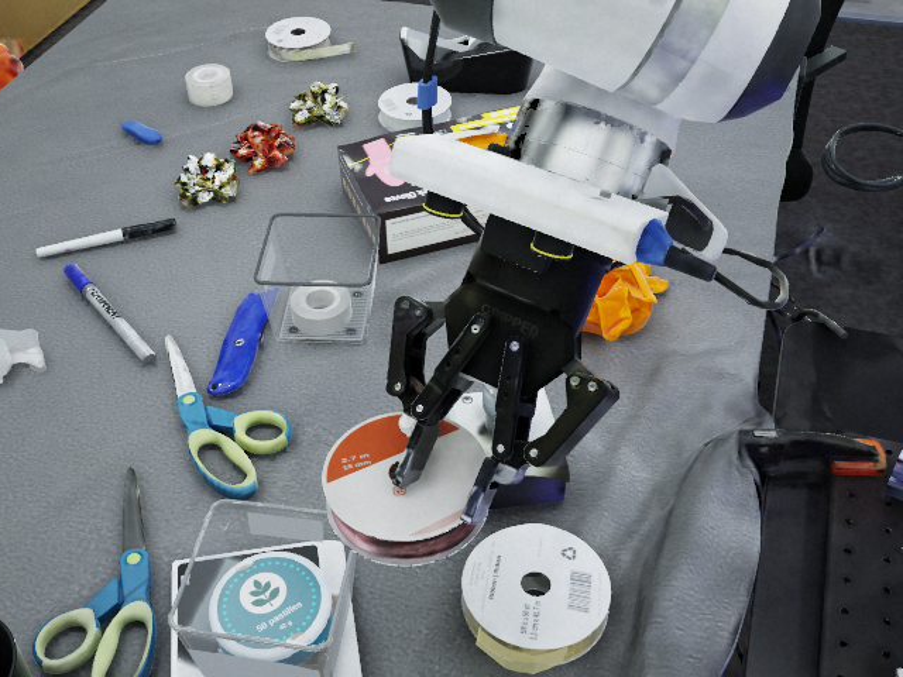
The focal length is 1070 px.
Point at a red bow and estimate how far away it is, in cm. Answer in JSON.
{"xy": [263, 148], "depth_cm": 115.6}
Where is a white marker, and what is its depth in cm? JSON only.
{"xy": [116, 234], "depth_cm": 106.3}
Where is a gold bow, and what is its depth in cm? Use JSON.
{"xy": [201, 178], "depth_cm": 110.0}
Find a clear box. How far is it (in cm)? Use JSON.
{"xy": [344, 305], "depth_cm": 89.5}
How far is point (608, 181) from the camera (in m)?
0.55
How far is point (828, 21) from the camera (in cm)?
143.6
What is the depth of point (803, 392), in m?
0.86
